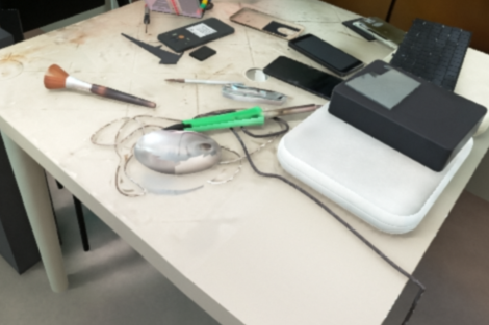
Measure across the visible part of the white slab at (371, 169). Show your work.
Physical span: about 22.6 cm
Edges: (278, 146), (444, 188)
Apparent span = sqrt((444 - 278)^2 + (188 - 146)^2) = 171 px
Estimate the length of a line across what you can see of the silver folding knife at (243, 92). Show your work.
Physical span: about 11.6 cm
Edges: (220, 89), (286, 100)
Apparent span = sqrt((286 - 220)^2 + (100 - 89)^2) = 67 px
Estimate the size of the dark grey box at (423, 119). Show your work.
Physical span: about 18.8 cm
Edges: (348, 77), (466, 143)
Apparent span = sqrt((466 - 348)^2 + (143 - 77)^2) = 135 px
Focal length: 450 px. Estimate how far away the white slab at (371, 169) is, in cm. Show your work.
Depth = focal length * physical span / apparent span = 450 * 22.6 / 171 = 59.5 cm
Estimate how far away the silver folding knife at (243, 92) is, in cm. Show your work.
Depth = focal length * physical span / apparent span = 450 * 11.6 / 67 = 77.9 cm
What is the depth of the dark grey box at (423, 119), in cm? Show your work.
Depth = focal length * physical span / apparent span = 450 * 18.8 / 135 = 62.7 cm
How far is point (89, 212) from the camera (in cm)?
145.5
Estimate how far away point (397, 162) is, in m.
0.627
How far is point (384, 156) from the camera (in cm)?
63.6
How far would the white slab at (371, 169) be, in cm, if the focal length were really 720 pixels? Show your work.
Depth = focal length * physical span / apparent span = 720 * 22.6 / 171 = 95.2 cm
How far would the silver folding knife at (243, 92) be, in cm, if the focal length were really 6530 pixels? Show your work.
Depth = focal length * physical span / apparent span = 6530 * 11.6 / 67 = 1130.6 cm
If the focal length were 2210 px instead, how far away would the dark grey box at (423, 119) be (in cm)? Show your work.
Depth = focal length * physical span / apparent span = 2210 * 18.8 / 135 = 307.8 cm
